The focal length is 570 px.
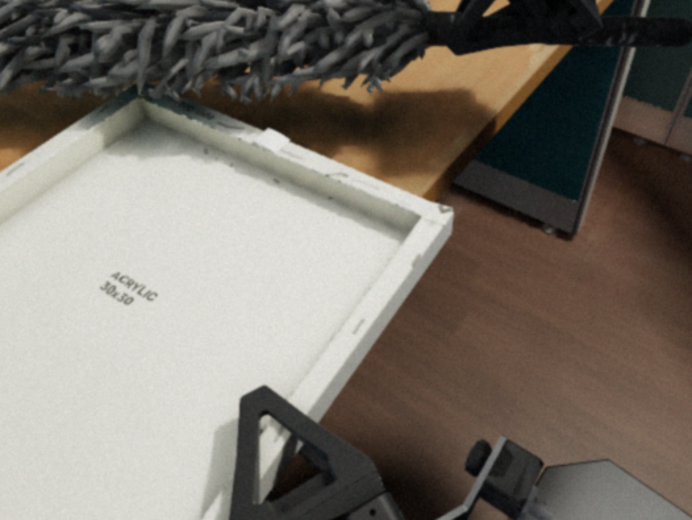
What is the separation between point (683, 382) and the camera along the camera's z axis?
41.94 inches

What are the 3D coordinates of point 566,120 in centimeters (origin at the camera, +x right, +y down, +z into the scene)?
(43.7, -27.7, 106.2)

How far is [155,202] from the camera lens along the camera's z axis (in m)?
0.436

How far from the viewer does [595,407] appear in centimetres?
105.8

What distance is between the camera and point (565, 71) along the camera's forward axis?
989mm

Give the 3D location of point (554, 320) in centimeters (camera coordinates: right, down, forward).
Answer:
(44.4, 12.3, 117.6)

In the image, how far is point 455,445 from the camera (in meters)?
1.049

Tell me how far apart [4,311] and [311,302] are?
0.192 m

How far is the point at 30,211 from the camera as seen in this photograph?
44.2cm

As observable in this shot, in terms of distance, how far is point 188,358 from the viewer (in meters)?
0.354

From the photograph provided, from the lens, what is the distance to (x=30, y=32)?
0.424 metres

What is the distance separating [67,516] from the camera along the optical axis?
0.308m

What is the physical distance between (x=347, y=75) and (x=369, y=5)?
5.0 centimetres

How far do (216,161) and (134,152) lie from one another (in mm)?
69

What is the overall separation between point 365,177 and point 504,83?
18.8 centimetres

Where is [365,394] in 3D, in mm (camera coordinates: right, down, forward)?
(44, 252, 1128)
